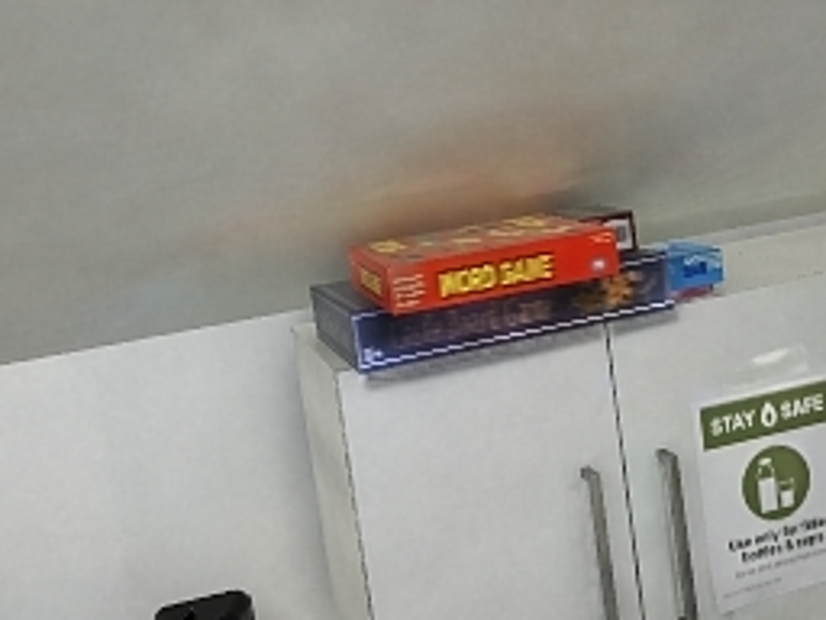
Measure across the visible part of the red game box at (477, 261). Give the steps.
Physical span ≈ 31.9 cm
Edge pixels: (355, 284), (615, 236)
Apparent span = √((615 - 355)² + (284 - 236)²) = 264 px
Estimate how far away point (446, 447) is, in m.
1.211
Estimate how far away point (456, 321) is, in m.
1.181
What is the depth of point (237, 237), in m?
1.231
